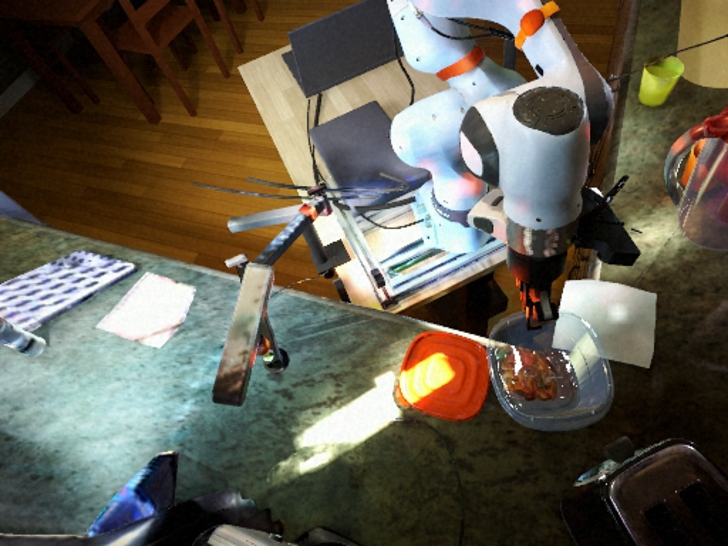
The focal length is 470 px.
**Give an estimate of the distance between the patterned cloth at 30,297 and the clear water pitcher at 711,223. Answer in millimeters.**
1457 millimetres

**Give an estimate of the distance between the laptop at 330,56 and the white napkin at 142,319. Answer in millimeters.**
926 millimetres

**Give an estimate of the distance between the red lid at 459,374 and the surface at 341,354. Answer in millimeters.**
230 millimetres

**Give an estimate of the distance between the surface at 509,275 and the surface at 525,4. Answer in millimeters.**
1498 millimetres

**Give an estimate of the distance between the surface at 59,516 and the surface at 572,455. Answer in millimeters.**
915 millimetres

